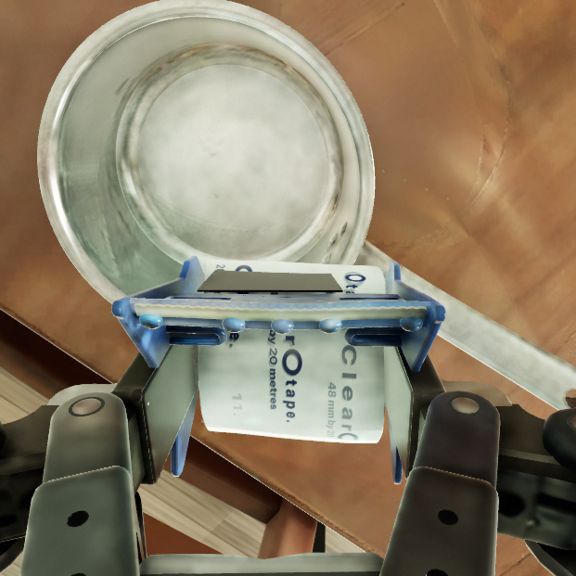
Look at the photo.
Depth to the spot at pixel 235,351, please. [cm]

13.4 cm.

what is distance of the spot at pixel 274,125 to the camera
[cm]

31.0 cm.

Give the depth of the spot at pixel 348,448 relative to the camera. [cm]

39.0 cm.

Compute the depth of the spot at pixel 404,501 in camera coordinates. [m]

0.065 m.

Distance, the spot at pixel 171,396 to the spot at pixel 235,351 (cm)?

2.3 cm.

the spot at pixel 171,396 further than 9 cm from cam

Yes.

